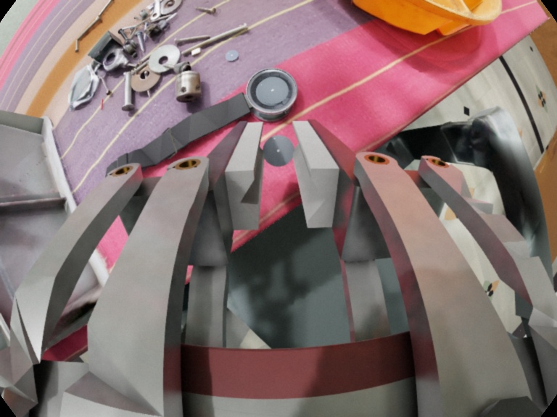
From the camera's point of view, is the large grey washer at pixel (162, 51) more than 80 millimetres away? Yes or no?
Yes.
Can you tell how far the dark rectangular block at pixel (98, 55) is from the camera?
Roughly 12.9 centimetres.
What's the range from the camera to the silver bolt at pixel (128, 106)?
Depth: 14.9 centimetres.
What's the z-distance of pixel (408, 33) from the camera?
It's roughly 14.0 centimetres from the lens.
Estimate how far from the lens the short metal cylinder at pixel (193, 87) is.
The short metal cylinder at pixel (193, 87) sits about 13.9 centimetres away.
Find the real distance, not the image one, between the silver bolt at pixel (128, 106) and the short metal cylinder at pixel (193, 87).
Estimated: 6.5 centimetres.
